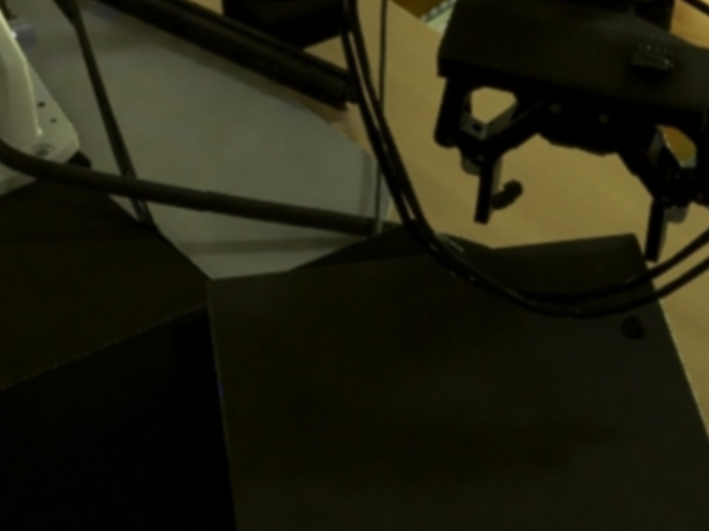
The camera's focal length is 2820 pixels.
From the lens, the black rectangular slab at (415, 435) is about 135 centimetres away.
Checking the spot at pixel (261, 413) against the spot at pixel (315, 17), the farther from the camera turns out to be the spot at pixel (315, 17).
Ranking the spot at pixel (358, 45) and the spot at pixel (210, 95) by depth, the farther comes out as the spot at pixel (210, 95).
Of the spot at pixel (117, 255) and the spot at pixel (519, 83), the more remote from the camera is the spot at pixel (117, 255).
